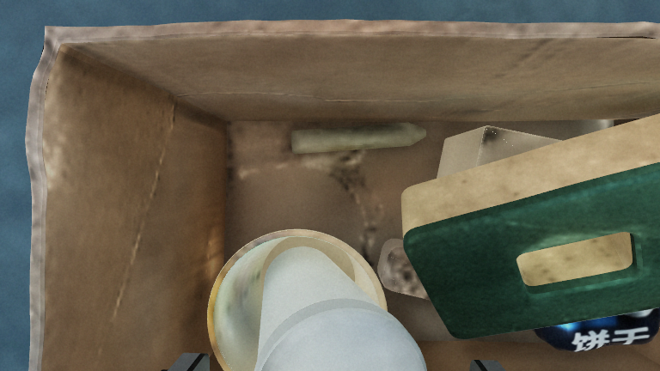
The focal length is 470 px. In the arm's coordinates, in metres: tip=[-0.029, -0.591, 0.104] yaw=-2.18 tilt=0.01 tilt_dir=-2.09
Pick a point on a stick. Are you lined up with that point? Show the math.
Stick: at (342, 141)
Where the gripper would land: (338, 367)
Offset right in the image ≈ 0.001 m
Offset up in the image ≈ 0.080 m
Image right, in the arm's axes = (cos(yaw), sin(yaw)) = (cos(-2.18), sin(-2.18)) = (-0.572, -0.820)
Image up, in the arm's axes = (-sin(yaw), cos(yaw)) = (0.820, -0.572)
Move = offset right × image right + offset up × image up = 0.001 × (-0.572, -0.820) + 0.080 × (0.820, -0.572) = (0.065, -0.047) m
New position = tip + move = (-0.029, -0.591) + (0.065, -0.047) = (0.036, -0.638) m
Distance to move = √(0.065² + (-0.047)²) = 0.080 m
Lined up (within 0.02 m)? 0.080 ≥ 0.02, so no
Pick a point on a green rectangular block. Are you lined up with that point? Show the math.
Green rectangular block: at (498, 222)
Where the gripper would land: (338, 367)
Offset right in the image ≈ 0.054 m
Offset up in the image ≈ 0.047 m
Image right, in the arm's axes = (cos(yaw), sin(yaw)) = (cos(-2.18), sin(-2.18)) = (-0.572, -0.820)
Image up, in the arm's axes = (-sin(yaw), cos(yaw)) = (0.820, -0.572)
Move = offset right × image right + offset up × image up = 0.054 × (-0.572, -0.820) + 0.047 × (0.820, -0.572) = (0.008, -0.071) m
New position = tip + move = (-0.029, -0.591) + (0.008, -0.071) = (-0.021, -0.662) m
Distance to move = √(0.008² + (-0.071)²) = 0.071 m
Lined up (within 0.02 m)? 0.071 ≥ 0.02, so no
